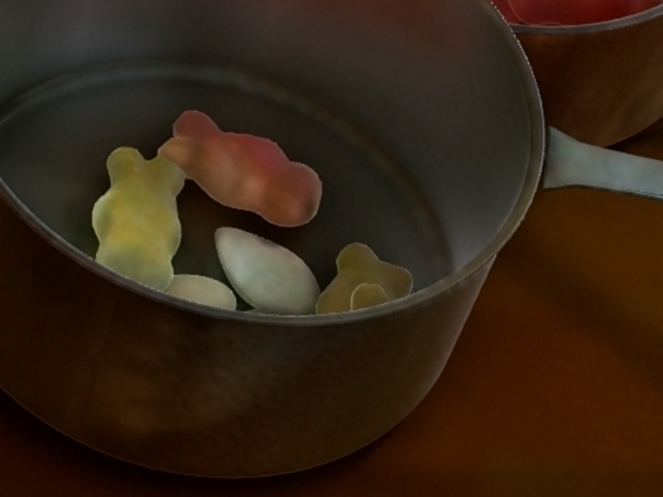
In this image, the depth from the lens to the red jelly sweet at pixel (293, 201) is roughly 0.443 m.
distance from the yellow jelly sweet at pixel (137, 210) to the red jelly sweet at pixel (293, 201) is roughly 0.024 m
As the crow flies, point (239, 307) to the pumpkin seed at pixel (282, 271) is 0.008 m.
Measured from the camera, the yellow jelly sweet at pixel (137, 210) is 0.434 m away.
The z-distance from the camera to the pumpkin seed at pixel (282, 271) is 0.440 m.
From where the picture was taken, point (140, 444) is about 0.412 m away.
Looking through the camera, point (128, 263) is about 0.429 m away.
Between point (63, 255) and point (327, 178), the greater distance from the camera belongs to point (327, 178).
